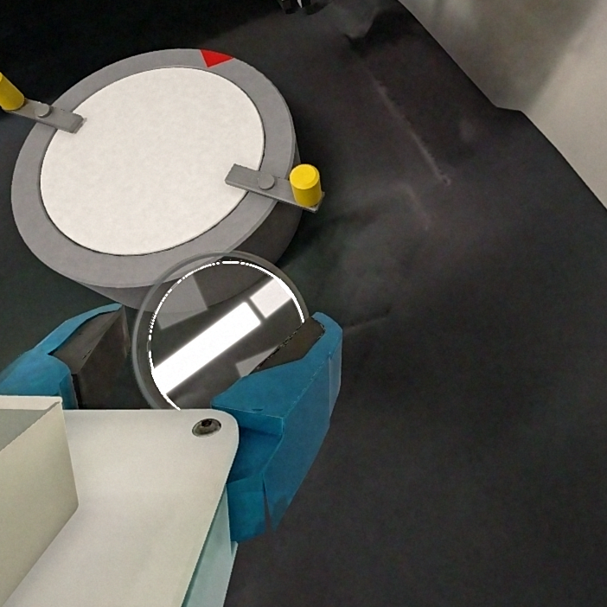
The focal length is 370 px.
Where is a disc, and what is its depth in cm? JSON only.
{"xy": [150, 174], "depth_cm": 26.8}
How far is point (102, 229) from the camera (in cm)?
25.4
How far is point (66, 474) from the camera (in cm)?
6.8
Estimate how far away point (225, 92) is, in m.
0.291
